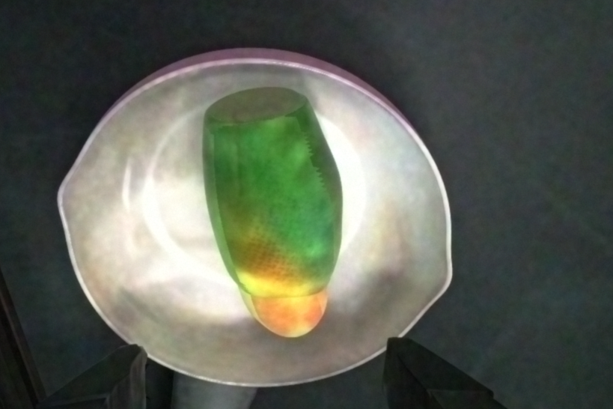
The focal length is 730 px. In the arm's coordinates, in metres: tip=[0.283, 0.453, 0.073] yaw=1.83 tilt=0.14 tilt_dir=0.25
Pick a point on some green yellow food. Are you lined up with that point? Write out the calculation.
Green yellow food: pixel (300, 231)
Spot straight below the gripper: (262, 242)
Error right in the picture: about 0.011 m
Error up in the picture: about 0.003 m
Picture right, in the arm's axes = (cos(yaw), sin(yaw)) = (cos(1.83), sin(1.83)) = (-0.256, 0.967)
Picture up, in the arm's axes = (-sin(yaw), cos(yaw)) = (-0.967, -0.256)
Move = error right * picture right + error up * picture up = 0.011 * (-0.256, 0.967) + 0.003 * (-0.967, -0.256) = (-0.006, 0.010) m
New position = tip + move = (0.283, 0.453) + (-0.006, 0.010) = (0.277, 0.463) m
Length of the move = sqrt((-0.006)^2 + 0.010^2) = 0.012 m
Lined up (within 0.02 m)? 0.012 < 0.02, so yes
